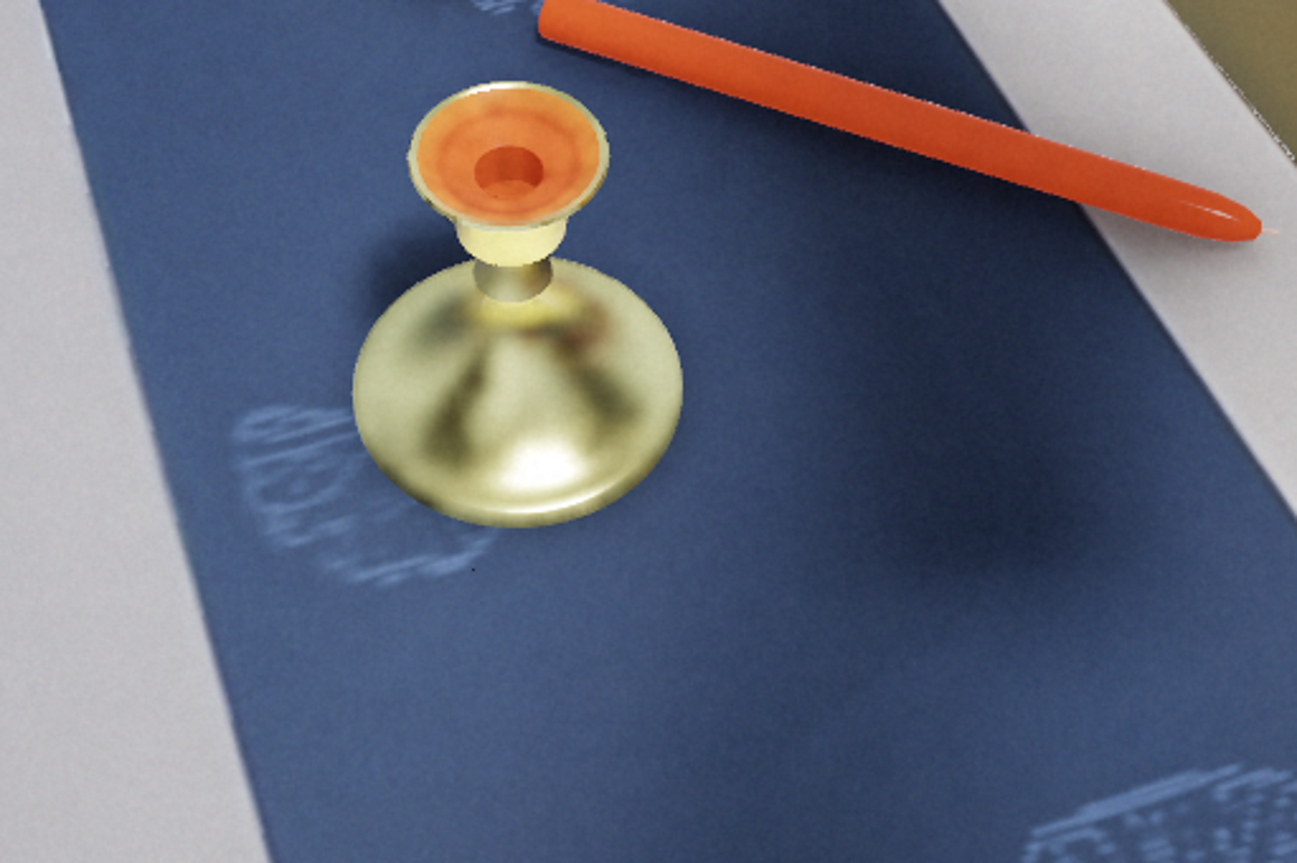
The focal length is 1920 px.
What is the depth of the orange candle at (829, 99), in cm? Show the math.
Actual span ≈ 16.6 cm
Endpoints: (540, 10), (1275, 236)
Span in pixels = √((1275 - 540)² + (236 - 10)²) = 769 px
Depth = focal length · actual span / span in pixels = 1920 · 16.6 / 769 = 41.4 cm
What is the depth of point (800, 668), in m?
0.350
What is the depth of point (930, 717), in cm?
34.3
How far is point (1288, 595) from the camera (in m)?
0.355
